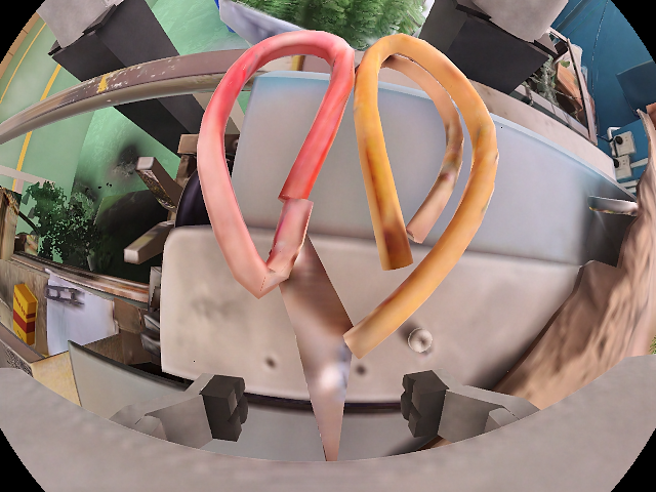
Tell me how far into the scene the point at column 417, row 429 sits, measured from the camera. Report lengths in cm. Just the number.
6.3
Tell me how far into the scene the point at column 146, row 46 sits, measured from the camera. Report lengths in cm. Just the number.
30.1
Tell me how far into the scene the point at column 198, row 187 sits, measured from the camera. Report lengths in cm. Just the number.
10.9
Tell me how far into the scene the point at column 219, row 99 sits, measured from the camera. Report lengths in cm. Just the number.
8.0
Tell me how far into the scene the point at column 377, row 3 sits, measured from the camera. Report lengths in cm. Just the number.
35.1
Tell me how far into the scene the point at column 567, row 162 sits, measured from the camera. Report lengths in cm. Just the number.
10.9
